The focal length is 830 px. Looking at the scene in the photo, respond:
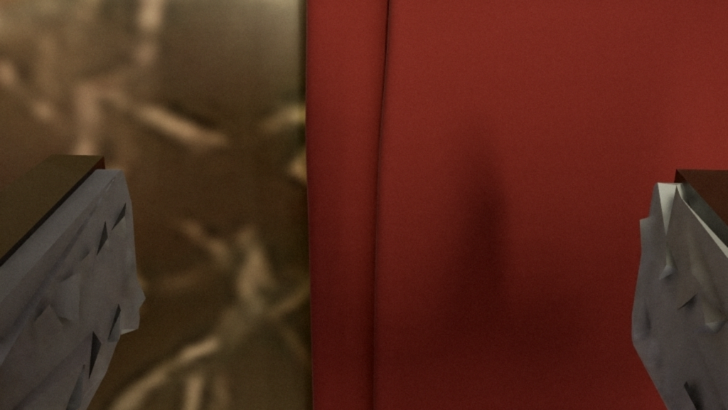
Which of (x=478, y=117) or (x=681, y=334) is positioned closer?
(x=681, y=334)

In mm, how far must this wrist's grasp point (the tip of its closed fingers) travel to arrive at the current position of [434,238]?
64

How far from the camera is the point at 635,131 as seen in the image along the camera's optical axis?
0.137m

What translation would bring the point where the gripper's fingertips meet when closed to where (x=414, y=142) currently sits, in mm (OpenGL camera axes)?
(6, 14, -56)

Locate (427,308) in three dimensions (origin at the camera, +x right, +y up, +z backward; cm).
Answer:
(1.1, -1.7, -13.9)

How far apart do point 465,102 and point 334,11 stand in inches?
0.96

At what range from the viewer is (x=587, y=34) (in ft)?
0.422

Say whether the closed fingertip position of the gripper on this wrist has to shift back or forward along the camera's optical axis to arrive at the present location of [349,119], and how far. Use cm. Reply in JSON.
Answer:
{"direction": "forward", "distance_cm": 5.6}

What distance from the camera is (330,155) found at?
12.8 cm

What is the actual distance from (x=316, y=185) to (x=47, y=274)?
7.7 centimetres

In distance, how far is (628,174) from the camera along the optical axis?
14.0cm

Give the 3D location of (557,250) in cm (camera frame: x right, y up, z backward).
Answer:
(3.3, -0.8, -14.2)

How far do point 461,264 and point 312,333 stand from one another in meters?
0.027

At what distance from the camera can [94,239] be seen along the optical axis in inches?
2.41

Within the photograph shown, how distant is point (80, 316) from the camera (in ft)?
0.195

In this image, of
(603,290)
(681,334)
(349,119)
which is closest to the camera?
(681,334)

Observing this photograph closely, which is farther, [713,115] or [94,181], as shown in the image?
[713,115]

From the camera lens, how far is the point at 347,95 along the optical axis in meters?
0.125

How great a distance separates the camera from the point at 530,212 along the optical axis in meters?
0.137

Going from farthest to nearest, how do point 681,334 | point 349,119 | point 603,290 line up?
point 603,290 → point 349,119 → point 681,334

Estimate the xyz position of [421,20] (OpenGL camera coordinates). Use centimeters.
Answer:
(0.8, 2.6, -12.0)

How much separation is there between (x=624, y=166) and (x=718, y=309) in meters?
0.090

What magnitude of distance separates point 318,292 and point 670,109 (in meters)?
0.065

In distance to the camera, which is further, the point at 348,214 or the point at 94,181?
the point at 348,214

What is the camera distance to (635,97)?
0.443 ft

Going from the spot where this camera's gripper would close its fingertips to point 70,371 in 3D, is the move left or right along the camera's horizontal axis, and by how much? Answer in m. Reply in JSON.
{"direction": "left", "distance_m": 0.022}
